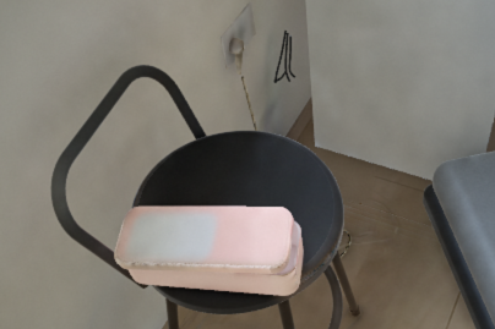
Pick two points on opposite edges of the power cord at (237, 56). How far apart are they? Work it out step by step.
True size ≈ 6.5 cm
Endpoints: (237, 38), (237, 73)
Apparent size = 73 − 38 = 35 px
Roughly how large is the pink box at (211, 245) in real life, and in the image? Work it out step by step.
True size ≈ 22.0 cm
Endpoints: (119, 238), (303, 253)
Apparent size = √((303 − 119)² + (253 − 238)²) = 185 px
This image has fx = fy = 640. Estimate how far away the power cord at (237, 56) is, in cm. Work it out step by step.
Distance = focal length × true size / apparent size = 640 × 6.5 / 35 = 118.9 cm
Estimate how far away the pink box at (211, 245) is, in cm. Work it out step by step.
Distance = focal length × true size / apparent size = 640 × 22.0 / 185 = 76.1 cm
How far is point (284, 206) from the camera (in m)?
0.839
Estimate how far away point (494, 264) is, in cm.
110.8
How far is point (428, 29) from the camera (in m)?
1.181
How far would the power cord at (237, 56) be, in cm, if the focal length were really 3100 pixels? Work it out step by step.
Distance = focal length × true size / apparent size = 3100 × 6.5 / 35 = 575.7 cm
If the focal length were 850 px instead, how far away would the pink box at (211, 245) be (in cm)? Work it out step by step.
Distance = focal length × true size / apparent size = 850 × 22.0 / 185 = 101.1 cm
